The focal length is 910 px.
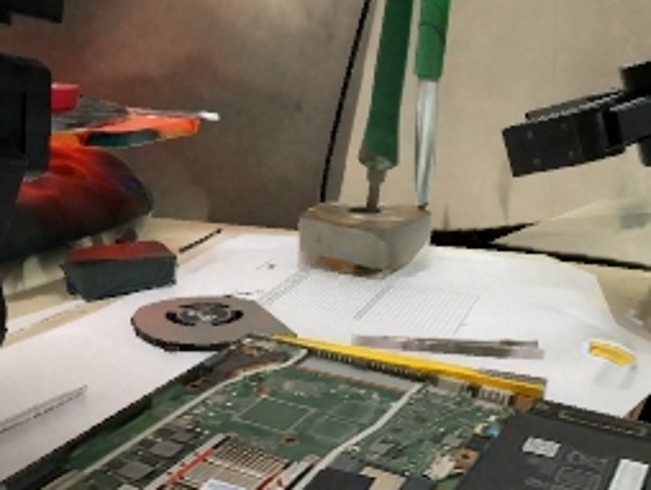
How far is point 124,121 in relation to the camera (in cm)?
61.9

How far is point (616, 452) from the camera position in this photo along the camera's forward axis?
335 mm

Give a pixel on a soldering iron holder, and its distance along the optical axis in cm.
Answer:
[357, 229], 60.9 cm

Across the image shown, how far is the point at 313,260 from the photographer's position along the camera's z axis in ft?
2.124

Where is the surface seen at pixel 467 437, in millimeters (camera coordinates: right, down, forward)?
(53, 72, 345)

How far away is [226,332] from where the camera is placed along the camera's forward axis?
0.495 m

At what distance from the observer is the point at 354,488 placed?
11.87 inches

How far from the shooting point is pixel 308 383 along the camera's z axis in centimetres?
38.8

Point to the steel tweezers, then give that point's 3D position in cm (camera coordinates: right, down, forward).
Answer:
(519, 345), at (10.2, 5.3, 48.9)

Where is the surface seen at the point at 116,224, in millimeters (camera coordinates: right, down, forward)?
(-152, -15, 651)

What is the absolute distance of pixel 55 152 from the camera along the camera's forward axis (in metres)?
0.676

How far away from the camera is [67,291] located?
1.898 feet
